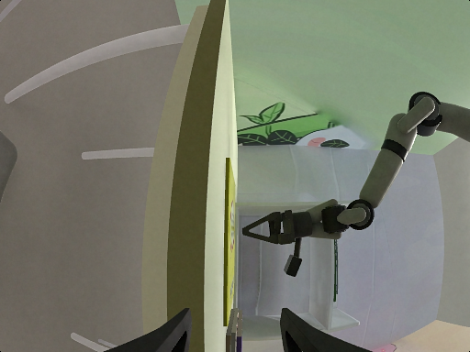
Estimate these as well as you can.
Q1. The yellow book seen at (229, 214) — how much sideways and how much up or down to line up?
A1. In the plane at right angles to the fingers, the tool must move to align with the yellow book seen at (229, 214) by 0.3 in to the left and 1.0 in up.

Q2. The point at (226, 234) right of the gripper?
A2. no

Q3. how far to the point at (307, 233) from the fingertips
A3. The separation between the fingertips and the point at (307, 233) measures 13.0 in.

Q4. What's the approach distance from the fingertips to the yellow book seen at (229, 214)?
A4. To be level with the yellow book seen at (229, 214), the gripper must still advance 5.9 in.

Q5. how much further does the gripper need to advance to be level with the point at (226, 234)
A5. The point at (226, 234) lies ahead of the gripper tips, along the gripper axis, by 5.5 in.

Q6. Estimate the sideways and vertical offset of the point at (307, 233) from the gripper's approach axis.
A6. In the gripper's own frame, pointing the fingers straight at the point at (307, 233) calls for a shift of 6.0 in to the right and 2.4 in down.

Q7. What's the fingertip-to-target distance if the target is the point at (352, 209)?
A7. The gap between the jaw tips and the point at (352, 209) is about 13.4 in.

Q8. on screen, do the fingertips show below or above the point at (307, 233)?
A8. The fingertips appear below the point at (307, 233) in the image.

